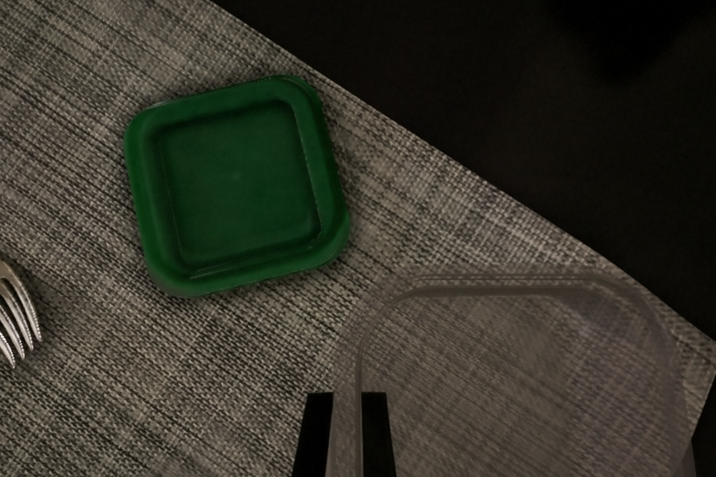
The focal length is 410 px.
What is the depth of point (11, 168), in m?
0.183
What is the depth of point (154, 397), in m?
0.174
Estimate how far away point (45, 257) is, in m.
0.180
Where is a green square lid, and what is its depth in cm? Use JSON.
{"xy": [191, 183], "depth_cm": 18.0}
